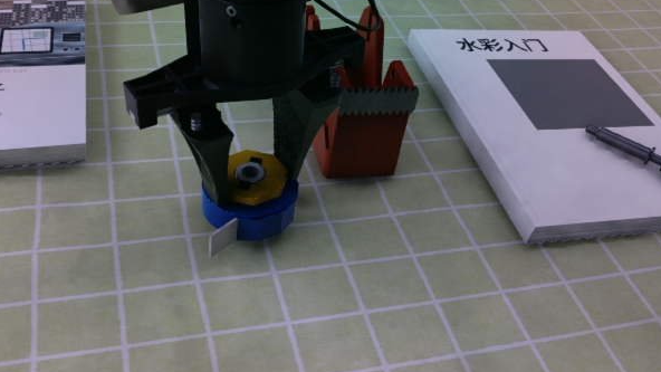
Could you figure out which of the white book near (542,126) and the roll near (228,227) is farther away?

The white book

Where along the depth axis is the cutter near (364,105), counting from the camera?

47.0cm

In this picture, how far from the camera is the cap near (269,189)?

44.1cm

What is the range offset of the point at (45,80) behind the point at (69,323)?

13.0cm

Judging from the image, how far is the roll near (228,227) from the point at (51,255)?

11.1cm

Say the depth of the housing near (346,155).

50.2cm

